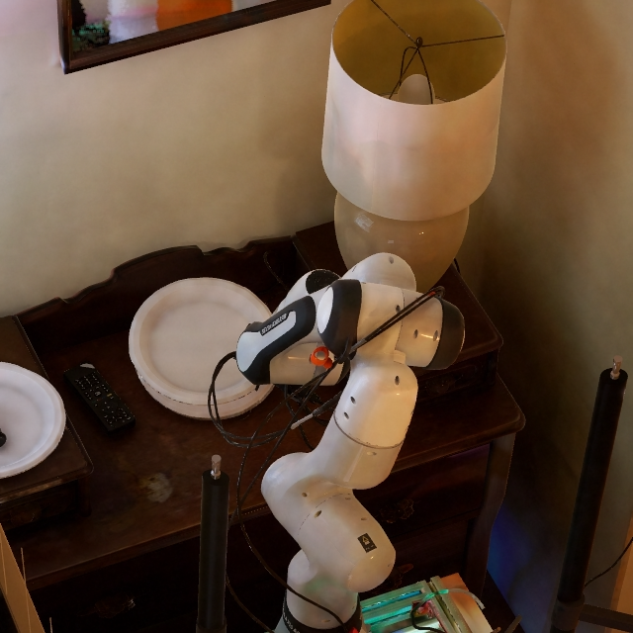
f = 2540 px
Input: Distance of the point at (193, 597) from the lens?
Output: 14.4 ft
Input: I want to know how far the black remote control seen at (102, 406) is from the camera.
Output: 14.3 ft
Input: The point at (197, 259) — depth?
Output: 14.7 ft
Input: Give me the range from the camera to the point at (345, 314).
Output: 11.9 ft
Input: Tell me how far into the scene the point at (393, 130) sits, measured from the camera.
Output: 13.2 ft
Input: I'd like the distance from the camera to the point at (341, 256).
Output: 14.8 ft
